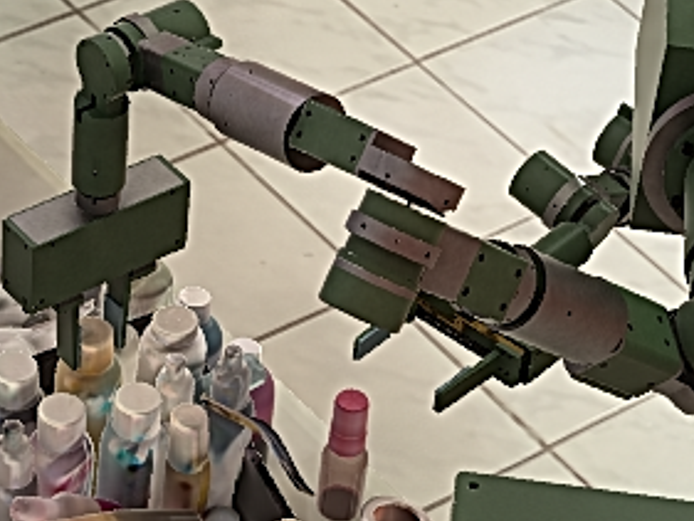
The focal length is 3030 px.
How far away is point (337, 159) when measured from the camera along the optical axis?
2137 millimetres

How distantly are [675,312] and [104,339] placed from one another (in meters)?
0.469

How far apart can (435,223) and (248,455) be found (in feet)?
1.774

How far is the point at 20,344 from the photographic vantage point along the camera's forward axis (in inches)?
105.58

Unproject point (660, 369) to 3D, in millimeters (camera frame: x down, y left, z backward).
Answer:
(84, -242, -2329)

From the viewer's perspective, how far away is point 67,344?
2.479 m

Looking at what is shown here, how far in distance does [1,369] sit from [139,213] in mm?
198

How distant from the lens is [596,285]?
2263 mm

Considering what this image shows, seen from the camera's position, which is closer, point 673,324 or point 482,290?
point 482,290

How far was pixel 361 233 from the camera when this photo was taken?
82.04 inches

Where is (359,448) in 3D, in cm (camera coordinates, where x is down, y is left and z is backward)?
(16.4, -1.1, -263.7)

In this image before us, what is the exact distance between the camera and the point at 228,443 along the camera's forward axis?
2562mm

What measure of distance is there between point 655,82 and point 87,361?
1.746 ft

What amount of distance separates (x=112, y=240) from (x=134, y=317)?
368mm

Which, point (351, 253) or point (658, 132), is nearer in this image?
point (351, 253)

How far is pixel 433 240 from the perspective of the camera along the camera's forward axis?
2093 mm

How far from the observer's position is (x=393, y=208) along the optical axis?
6.825ft

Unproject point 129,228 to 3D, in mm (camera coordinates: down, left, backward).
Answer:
(-26, 174, -2418)

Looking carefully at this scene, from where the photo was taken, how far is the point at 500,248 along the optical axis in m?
2.172

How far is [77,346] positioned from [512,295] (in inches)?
17.93
